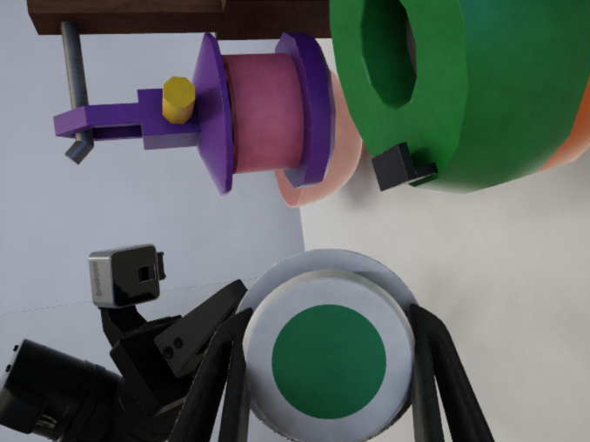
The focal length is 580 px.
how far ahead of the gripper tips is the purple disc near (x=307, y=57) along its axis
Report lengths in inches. 9.8 inches from the fingertips.
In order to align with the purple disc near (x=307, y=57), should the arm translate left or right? left
